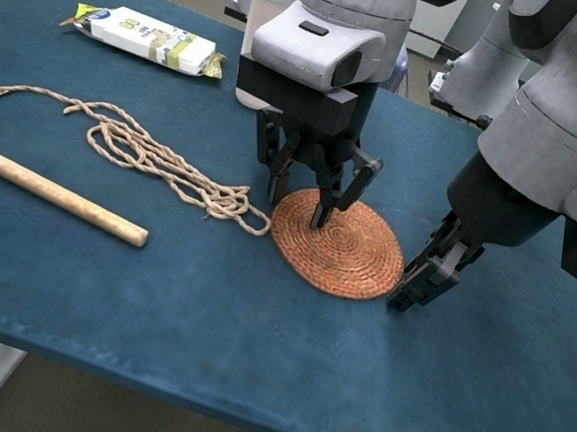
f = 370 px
[request] Out of the spot at pixel 450,221 and the spot at pixel 514,332, which one is the farther away?
A. the spot at pixel 514,332 B. the spot at pixel 450,221
[reply] A
[request] Distance of the beige twisted rope at pixel 178,161 from the lens?
A. 68.5cm B. 42.4cm
[reply] B
[request] Now find how far the beige twisted rope at pixel 178,161 is from the light wooden stick at pixel 140,235.
A. 12.7cm B. 20.5cm
[reply] A
[request] From where this photo was taken, how far away is the spot at pixel 350,395?
A. 29.9cm B. 15.7cm
[reply] A
[request] does the camera sit more than 40cm from the light wooden stick at pixel 140,235
A. No B. Yes
[reply] A
